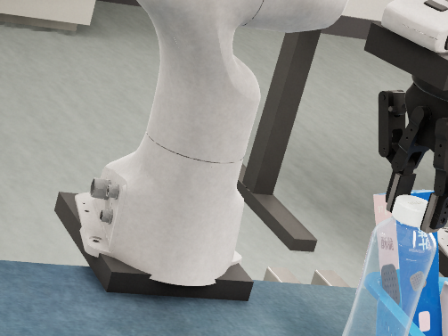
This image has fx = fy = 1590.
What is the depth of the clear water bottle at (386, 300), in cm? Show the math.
True size ≈ 5.6 cm
Edges: (356, 291), (415, 310)
Size in pixels = √((415 − 356)² + (310 − 291)²) = 62 px
Depth = focal length × true size / size in pixels = 1590 × 5.6 / 62 = 143.6 cm
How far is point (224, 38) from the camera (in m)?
1.63
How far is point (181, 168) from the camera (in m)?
1.69
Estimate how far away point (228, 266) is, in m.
1.79
